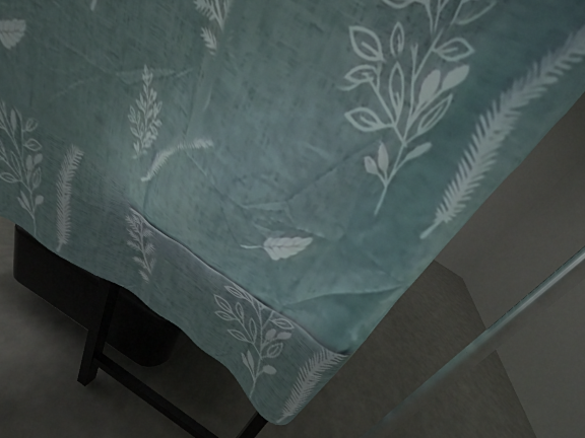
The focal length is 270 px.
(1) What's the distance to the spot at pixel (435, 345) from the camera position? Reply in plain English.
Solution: 1.816m.
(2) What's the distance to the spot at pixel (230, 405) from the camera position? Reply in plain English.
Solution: 1.003m.
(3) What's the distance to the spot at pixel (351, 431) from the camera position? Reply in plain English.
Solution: 1.086m.
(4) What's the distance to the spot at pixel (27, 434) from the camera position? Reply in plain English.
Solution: 0.777m.
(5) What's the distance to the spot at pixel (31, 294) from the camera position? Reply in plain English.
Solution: 1.070m.
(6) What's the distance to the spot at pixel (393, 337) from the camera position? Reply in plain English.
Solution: 1.697m.
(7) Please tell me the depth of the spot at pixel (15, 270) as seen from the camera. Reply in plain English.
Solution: I'd say 0.974m.
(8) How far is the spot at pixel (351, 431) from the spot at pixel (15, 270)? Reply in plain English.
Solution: The distance is about 1.364m.
